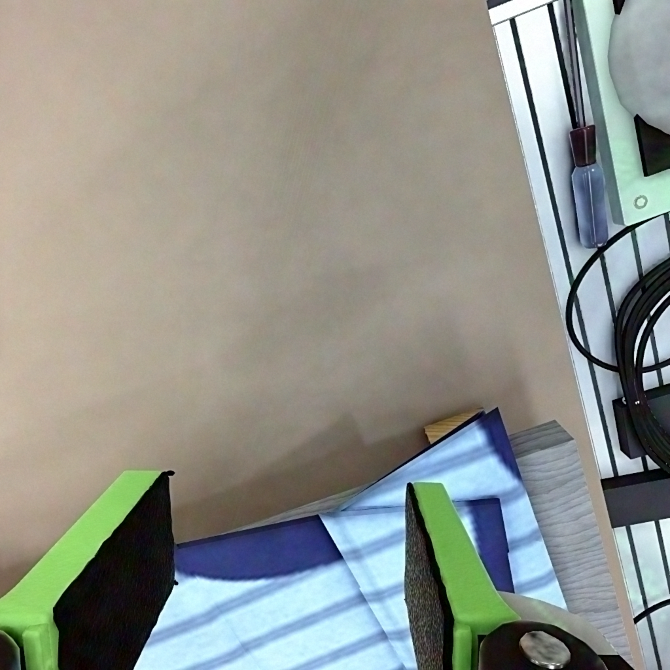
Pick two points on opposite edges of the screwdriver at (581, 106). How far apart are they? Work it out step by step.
True size ≈ 16.9 cm
Edge pixels: (575, 26), (593, 247)
Size in the image = √((593 - 575)² + (247 - 26)²) = 222 px
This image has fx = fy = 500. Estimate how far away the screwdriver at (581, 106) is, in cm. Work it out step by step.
Depth = focal length · true size / size in the image = 500 · 16.9 / 222 = 38.1 cm
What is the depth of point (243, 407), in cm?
31.3
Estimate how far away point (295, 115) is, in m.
0.27
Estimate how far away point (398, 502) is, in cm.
22.0
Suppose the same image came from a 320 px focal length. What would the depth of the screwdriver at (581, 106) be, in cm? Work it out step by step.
Depth = focal length · true size / size in the image = 320 · 16.9 / 222 = 24.4 cm
